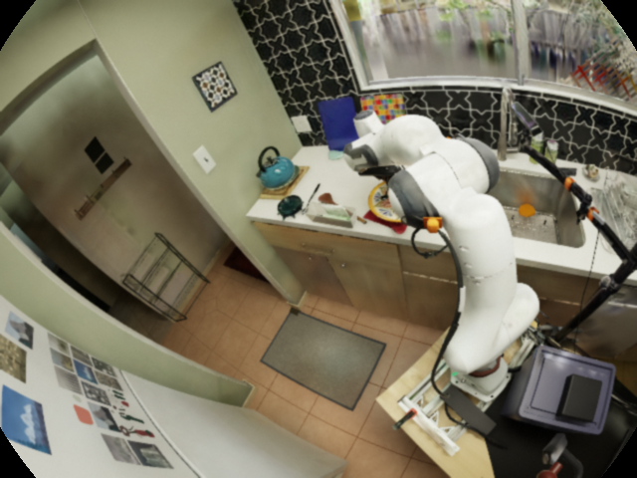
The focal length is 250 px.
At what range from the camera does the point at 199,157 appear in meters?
1.046

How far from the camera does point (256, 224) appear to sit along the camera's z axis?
137.6 centimetres

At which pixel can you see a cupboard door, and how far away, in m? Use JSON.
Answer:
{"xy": [319, 283], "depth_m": 1.658}

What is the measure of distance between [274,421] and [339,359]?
63.4 cm

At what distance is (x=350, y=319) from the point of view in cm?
173.1

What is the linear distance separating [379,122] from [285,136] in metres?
0.926

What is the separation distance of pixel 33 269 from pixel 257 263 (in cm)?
121.4

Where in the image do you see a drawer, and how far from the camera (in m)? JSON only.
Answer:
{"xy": [293, 235], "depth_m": 1.276}

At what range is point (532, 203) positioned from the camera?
951 millimetres

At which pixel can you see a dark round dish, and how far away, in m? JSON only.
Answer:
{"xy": [291, 204], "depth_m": 1.226}

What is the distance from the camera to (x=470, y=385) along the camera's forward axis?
1.980 feet

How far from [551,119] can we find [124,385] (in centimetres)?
204.7

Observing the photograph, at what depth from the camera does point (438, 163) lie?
14.46 inches

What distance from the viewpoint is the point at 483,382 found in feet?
1.774

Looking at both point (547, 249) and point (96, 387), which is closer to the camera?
point (96, 387)

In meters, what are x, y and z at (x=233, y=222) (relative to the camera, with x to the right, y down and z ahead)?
(-0.449, -0.087, 1.292)

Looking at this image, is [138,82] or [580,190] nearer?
[580,190]

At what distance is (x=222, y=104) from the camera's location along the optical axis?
1076 millimetres

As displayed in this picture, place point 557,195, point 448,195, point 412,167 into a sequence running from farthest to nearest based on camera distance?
point 557,195, point 412,167, point 448,195

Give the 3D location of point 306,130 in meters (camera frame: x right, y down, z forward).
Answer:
(-0.079, -0.686, 1.521)

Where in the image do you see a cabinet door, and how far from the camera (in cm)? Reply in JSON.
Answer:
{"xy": [381, 300], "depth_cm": 142.7}

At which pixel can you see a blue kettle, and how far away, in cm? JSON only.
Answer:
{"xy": [280, 178], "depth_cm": 128.1}
